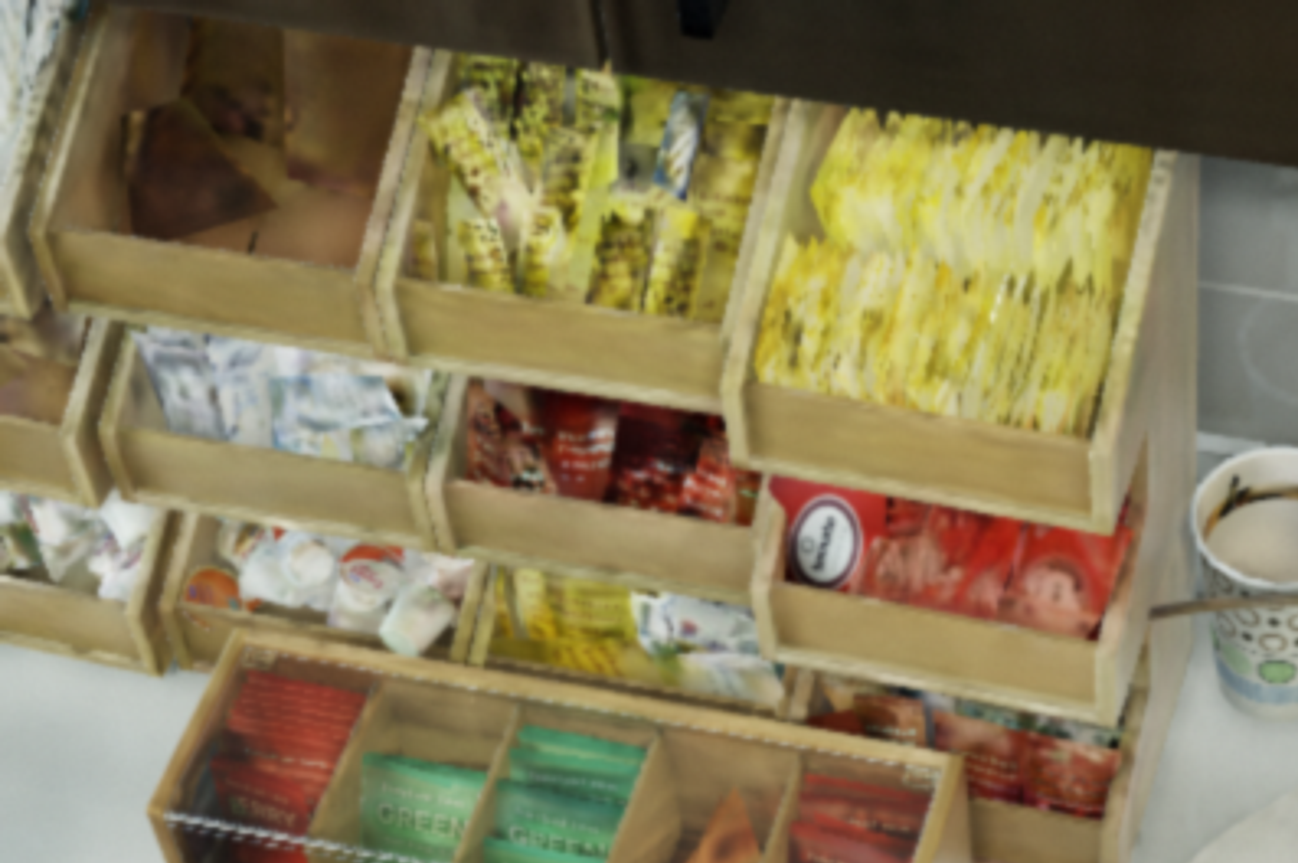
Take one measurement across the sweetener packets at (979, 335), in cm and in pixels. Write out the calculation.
Actual size ≈ 14.2 cm
Edges: (768, 299), (1104, 357)
Size in pixels = √((1104 − 768)² + (357 − 299)²) = 341 px
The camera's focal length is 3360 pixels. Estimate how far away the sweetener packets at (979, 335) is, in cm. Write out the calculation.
Distance = focal length × actual size ÷ size in pixels = 3360 × 14.2 ÷ 341 = 139.9 cm
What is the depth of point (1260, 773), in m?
1.623
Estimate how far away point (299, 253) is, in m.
1.511
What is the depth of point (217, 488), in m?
1.593
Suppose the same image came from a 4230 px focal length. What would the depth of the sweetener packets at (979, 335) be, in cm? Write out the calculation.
Distance = focal length × actual size ÷ size in pixels = 4230 × 14.2 ÷ 341 = 176.1 cm
